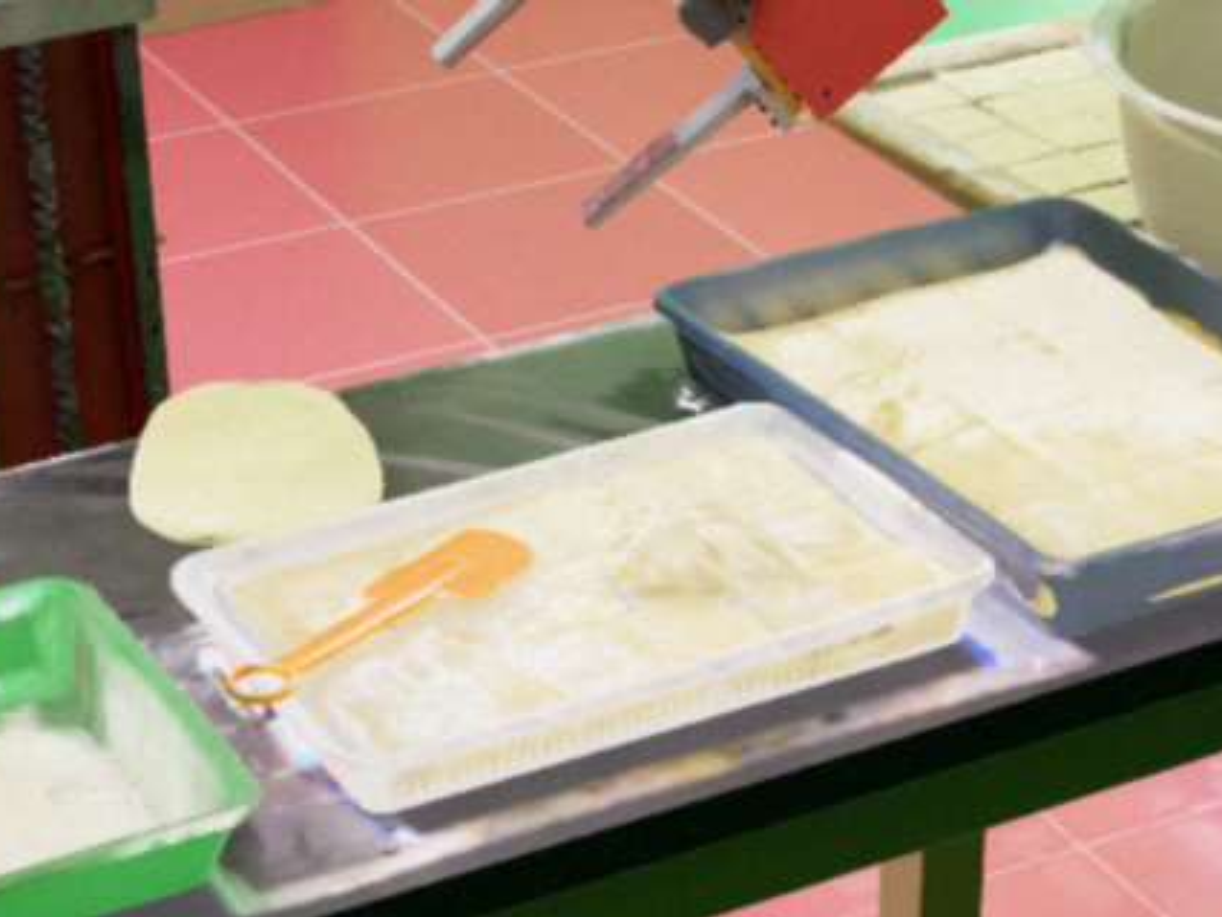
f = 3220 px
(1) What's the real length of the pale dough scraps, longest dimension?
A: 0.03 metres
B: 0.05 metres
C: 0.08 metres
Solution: C
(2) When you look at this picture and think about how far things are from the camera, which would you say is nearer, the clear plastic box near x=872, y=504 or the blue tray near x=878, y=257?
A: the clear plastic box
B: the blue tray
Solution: A
